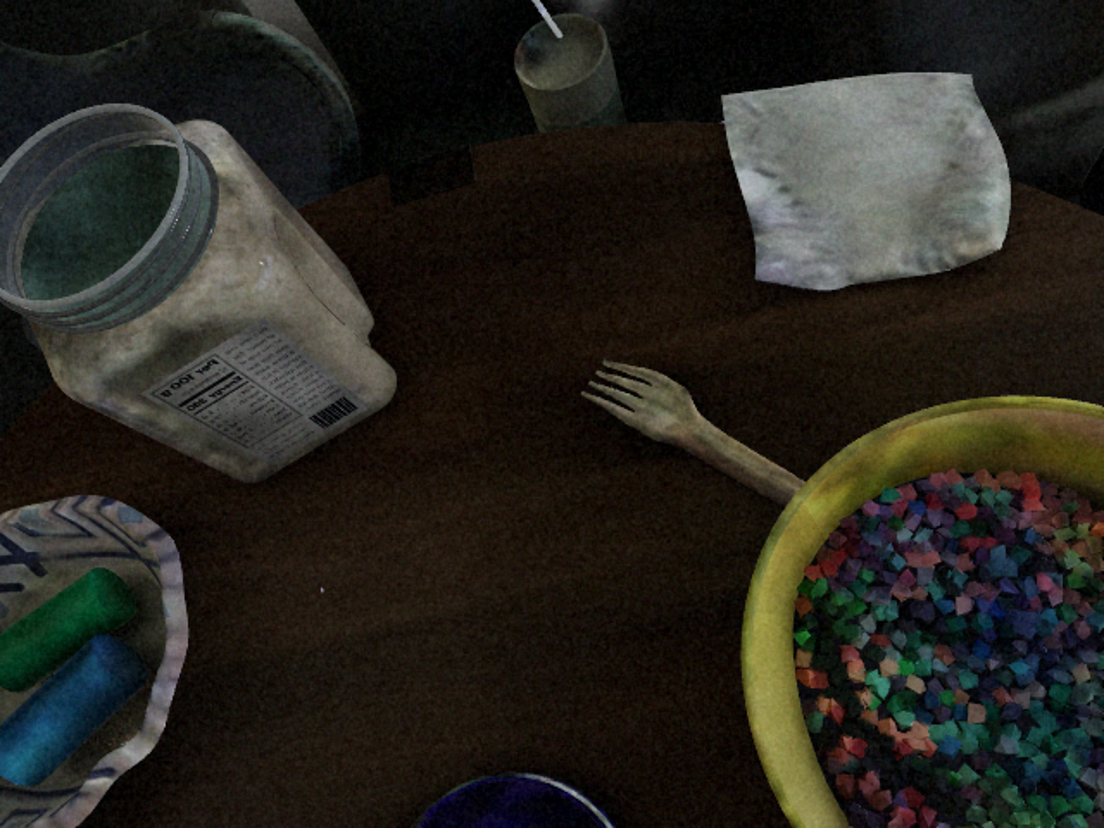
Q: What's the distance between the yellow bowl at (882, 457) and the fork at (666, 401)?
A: 99 millimetres
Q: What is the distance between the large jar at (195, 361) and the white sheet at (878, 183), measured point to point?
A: 307 millimetres
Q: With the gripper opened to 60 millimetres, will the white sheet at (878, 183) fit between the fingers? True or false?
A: False
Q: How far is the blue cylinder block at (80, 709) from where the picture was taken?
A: 343 millimetres
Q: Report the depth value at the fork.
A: 356 millimetres
